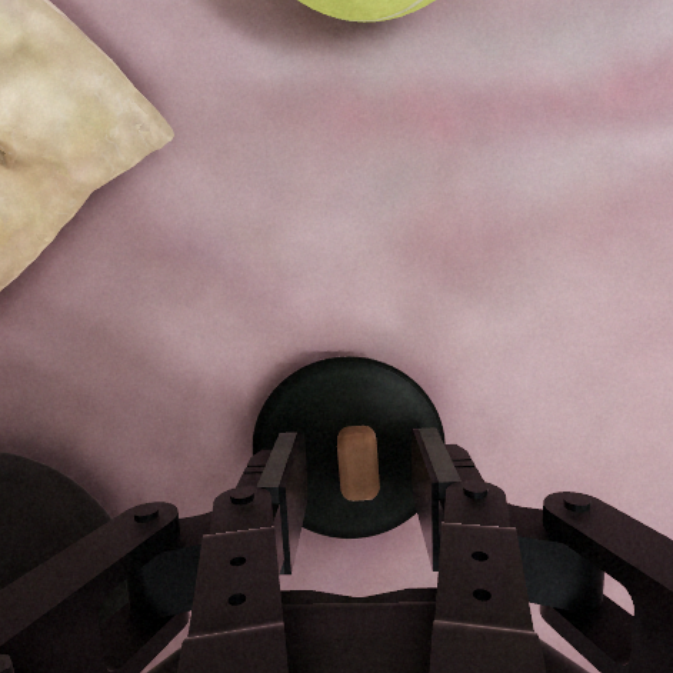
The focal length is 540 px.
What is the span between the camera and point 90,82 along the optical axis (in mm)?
150

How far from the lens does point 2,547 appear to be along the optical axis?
0.472ft

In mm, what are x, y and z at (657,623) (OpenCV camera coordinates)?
(49, 44, 81)

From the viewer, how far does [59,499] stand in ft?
0.544

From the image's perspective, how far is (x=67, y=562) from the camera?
9.3 centimetres

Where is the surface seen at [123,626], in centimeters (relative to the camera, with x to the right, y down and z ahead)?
(-4.2, 5.7, 10.4)

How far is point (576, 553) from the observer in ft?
0.327

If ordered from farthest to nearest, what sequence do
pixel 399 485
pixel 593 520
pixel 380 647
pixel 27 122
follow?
pixel 399 485 > pixel 27 122 > pixel 593 520 > pixel 380 647

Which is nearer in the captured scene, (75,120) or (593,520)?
(593,520)

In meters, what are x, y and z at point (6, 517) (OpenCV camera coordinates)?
(-0.093, 0.051, 0.151)

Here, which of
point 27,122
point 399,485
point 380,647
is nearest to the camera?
point 380,647

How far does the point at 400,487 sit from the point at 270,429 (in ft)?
0.144

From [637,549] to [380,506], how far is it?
0.087m

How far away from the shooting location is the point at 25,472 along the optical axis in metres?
0.167

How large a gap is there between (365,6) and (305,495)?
0.406ft

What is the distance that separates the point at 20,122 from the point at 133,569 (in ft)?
0.379

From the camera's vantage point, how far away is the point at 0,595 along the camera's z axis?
85 mm

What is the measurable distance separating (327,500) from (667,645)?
0.100m

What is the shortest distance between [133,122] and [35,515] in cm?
11.8

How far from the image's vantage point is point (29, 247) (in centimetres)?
15.7

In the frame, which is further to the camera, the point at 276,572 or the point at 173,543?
the point at 173,543

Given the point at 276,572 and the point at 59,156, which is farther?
the point at 59,156

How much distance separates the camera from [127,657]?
9.6cm
